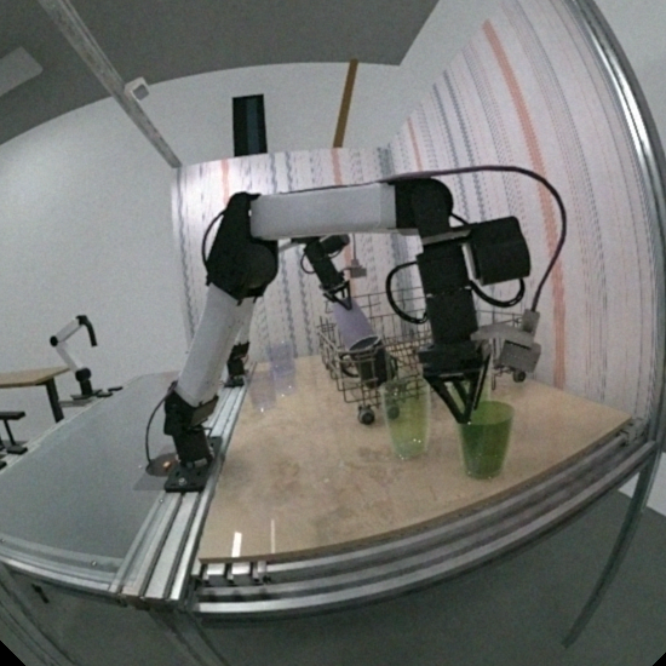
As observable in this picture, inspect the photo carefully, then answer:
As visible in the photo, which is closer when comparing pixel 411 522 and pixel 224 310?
pixel 411 522

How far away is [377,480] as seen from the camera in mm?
435

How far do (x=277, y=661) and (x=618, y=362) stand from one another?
1.180m

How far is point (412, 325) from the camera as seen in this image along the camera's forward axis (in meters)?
1.510

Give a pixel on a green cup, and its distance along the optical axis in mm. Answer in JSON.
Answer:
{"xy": [487, 447], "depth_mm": 362}

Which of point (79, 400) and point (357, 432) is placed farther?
point (79, 400)

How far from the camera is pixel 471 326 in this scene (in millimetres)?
331

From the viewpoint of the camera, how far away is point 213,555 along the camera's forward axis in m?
0.298

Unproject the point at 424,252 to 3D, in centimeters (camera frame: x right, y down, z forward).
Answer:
(9.9, -8.6, 33.4)

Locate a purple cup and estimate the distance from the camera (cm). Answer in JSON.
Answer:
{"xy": [346, 322], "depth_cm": 85.1}

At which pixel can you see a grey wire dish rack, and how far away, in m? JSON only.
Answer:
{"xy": [366, 413], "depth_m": 0.629}

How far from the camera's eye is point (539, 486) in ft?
1.127

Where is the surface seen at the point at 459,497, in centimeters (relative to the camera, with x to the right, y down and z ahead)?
(15.9, 21.1, 35.8)

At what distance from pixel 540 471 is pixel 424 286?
0.306 metres

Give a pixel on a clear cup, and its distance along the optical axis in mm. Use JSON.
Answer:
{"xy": [254, 385], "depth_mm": 761}

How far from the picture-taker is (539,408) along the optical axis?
1.768 ft

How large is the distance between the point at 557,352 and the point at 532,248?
25.7cm

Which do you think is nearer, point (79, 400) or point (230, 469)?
point (230, 469)

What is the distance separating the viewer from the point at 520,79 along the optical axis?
50.3 cm

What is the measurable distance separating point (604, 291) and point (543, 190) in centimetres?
27.0

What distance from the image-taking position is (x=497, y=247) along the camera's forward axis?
306 mm
